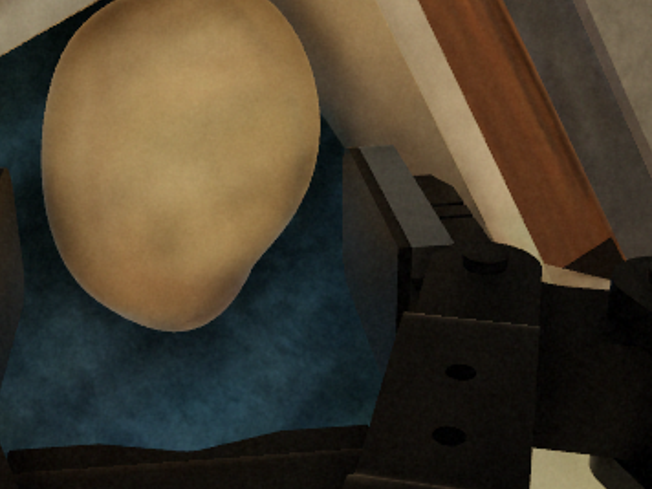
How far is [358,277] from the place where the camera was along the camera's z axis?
152 mm

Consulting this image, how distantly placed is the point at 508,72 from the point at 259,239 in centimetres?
12.0

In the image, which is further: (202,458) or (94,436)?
(94,436)

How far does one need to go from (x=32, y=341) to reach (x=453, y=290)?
87 mm

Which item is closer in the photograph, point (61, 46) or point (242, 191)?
point (242, 191)

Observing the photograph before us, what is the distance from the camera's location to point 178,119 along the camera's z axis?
0.484ft

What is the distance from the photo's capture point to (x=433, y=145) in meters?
0.160

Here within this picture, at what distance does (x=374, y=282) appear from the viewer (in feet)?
0.458

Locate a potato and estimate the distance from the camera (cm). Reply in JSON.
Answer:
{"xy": [141, 130], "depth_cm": 14.8}

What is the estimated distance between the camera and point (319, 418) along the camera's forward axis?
0.587 ft

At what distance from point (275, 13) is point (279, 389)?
0.062 metres

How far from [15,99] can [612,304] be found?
0.106 metres

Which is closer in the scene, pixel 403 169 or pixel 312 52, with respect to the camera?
pixel 403 169

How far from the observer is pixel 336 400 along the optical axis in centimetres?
18.0

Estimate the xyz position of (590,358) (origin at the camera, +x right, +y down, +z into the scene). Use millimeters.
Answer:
(27, 12, 113)

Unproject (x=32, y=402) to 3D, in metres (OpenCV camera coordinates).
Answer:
(-0.048, 0.026, 0.172)

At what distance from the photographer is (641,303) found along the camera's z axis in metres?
0.109

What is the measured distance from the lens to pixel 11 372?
17.0 centimetres
